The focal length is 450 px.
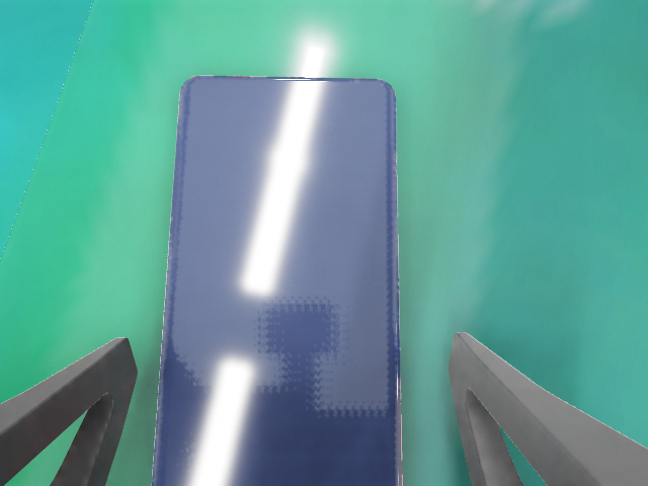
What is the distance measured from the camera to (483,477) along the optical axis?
10.1cm

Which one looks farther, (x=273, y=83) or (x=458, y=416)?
(x=273, y=83)

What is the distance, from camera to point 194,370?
0.133 m

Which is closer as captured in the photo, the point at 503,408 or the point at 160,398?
the point at 503,408

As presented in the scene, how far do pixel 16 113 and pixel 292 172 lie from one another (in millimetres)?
98

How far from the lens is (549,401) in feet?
0.271

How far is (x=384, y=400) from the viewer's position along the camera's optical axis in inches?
5.21

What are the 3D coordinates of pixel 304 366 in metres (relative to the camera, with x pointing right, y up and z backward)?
(-0.006, -0.037, -0.134)

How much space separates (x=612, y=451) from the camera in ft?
0.223

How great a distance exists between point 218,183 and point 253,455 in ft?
0.270

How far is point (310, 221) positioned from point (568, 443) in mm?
91

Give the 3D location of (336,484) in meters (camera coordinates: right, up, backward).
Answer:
(0.004, -0.069, -0.128)

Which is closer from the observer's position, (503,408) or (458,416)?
(503,408)

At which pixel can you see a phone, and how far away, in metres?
[262,212], 0.142 metres

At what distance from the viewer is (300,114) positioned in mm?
147

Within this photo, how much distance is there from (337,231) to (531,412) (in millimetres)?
77

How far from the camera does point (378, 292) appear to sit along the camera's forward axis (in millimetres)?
138

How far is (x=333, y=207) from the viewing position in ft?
0.466
